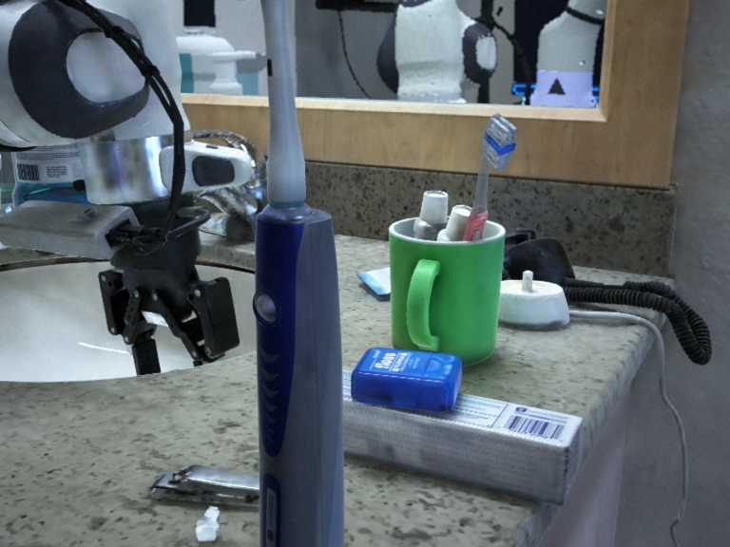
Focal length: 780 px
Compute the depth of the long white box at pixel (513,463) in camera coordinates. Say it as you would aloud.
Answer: fourteen inches
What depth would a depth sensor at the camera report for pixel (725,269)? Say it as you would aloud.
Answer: twenty-seven inches
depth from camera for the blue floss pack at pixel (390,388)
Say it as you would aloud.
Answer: fifteen inches
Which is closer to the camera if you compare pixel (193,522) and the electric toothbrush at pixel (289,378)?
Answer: the electric toothbrush at pixel (289,378)
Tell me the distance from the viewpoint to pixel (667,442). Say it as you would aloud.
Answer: thirty inches
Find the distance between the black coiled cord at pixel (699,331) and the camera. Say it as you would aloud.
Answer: twenty-four inches
